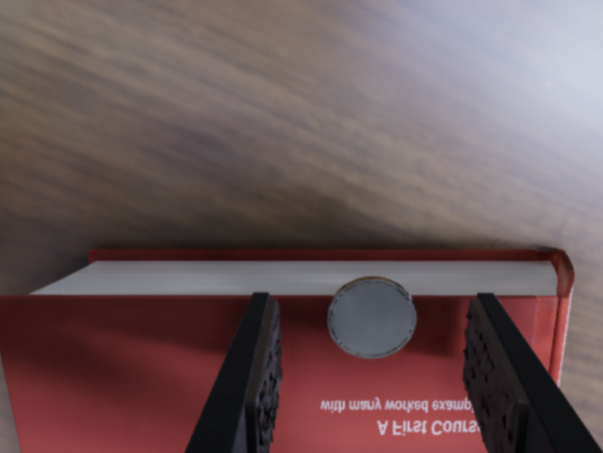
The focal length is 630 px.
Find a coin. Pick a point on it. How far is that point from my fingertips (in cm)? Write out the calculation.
Where the fingertips would meet: at (372, 339), depth ≈ 16.2 cm
Coin: at (387, 325), depth ≈ 17.0 cm
Ahead = object depth - fingertip depth = 17.0 - 16.2 = 0.8 cm
Right of the fingertips ≈ 0.4 cm
Down from the fingertips ≈ -0.3 cm
Distance = √(ahead² + right² + down²) = √(0.8² + 0.4² + (-0.3)²) = 0.9 cm
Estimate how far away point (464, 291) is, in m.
0.18
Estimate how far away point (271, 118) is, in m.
0.19
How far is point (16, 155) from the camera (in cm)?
19.4
